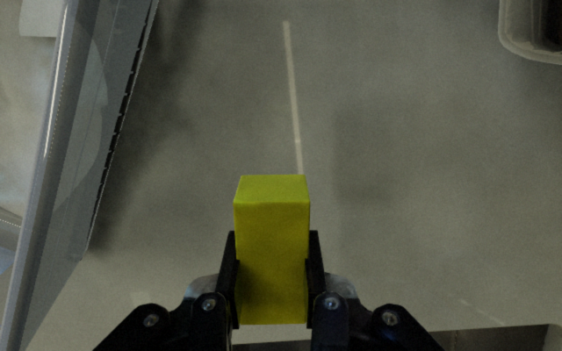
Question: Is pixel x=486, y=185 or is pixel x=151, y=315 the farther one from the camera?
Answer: Pixel x=486, y=185

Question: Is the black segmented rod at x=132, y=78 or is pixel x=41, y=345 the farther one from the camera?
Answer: Pixel x=41, y=345

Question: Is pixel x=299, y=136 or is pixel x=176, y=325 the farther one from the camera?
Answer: Pixel x=299, y=136

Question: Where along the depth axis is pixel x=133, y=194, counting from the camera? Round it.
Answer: 9 inches

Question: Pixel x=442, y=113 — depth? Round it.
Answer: 8 inches

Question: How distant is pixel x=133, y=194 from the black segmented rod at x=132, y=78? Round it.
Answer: 3 inches

